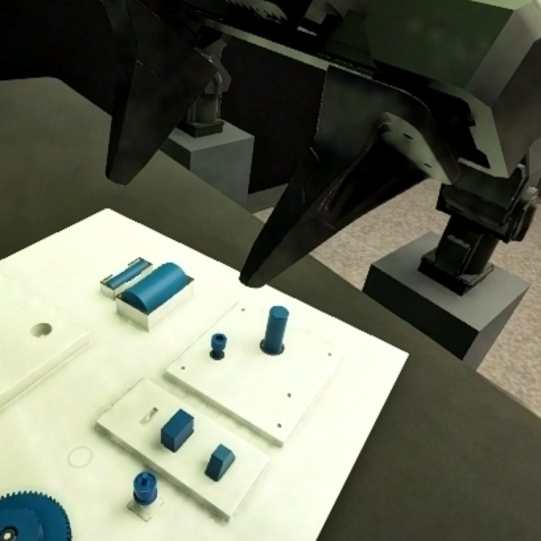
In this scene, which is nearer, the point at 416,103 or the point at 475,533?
the point at 416,103

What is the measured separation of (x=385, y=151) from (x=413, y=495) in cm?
26.9

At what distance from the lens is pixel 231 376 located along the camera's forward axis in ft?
1.209

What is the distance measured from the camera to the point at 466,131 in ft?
0.458

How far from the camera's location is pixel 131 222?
0.543 meters

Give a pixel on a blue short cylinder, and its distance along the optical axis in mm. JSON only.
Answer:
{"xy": [273, 323], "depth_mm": 376}

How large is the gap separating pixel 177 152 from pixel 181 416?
0.555 metres

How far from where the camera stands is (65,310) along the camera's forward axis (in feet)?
1.351

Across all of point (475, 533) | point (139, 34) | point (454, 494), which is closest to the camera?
point (139, 34)

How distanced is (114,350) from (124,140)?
230 mm

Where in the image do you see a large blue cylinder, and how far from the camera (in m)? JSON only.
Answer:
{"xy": [143, 294], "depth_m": 0.397}

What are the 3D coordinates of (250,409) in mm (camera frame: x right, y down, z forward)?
(-16, 105, 346)

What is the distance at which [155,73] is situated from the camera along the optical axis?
20.2cm

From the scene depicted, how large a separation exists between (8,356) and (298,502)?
240mm

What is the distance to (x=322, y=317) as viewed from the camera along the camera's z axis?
0.456m

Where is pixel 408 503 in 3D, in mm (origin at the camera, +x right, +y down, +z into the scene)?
(96, 163, 322)

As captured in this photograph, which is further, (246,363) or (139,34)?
(246,363)

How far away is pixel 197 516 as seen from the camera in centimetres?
28.6

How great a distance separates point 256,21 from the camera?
0.576 feet
